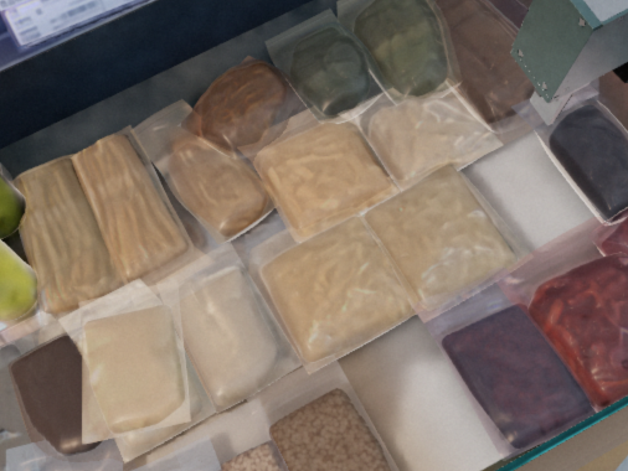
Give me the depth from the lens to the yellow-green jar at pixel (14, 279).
It's about 0.667 meters away.
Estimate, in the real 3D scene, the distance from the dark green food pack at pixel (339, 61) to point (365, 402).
It comes to 0.353 meters.
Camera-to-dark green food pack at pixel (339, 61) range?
I'd estimate 0.764 meters.
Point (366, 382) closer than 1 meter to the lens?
Yes
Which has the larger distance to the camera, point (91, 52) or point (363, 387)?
Point (91, 52).
